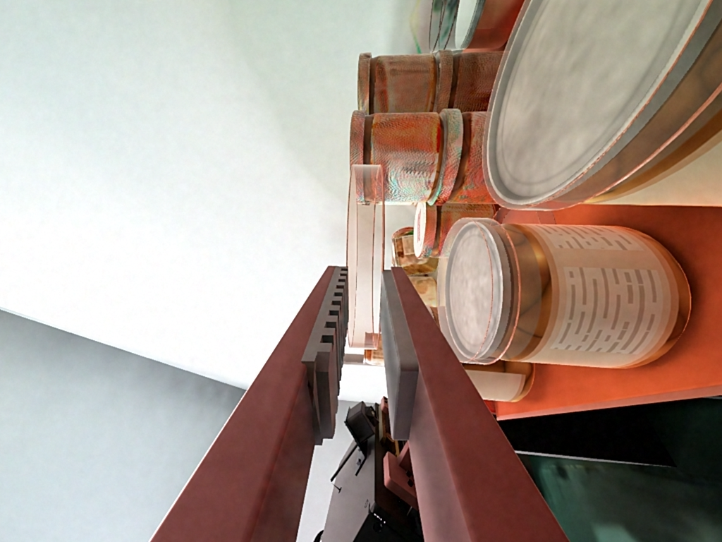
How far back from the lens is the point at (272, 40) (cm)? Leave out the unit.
41.6
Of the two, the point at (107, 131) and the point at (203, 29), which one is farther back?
point at (107, 131)
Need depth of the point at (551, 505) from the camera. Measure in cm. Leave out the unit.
102.4
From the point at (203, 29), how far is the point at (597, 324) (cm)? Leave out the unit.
70.6
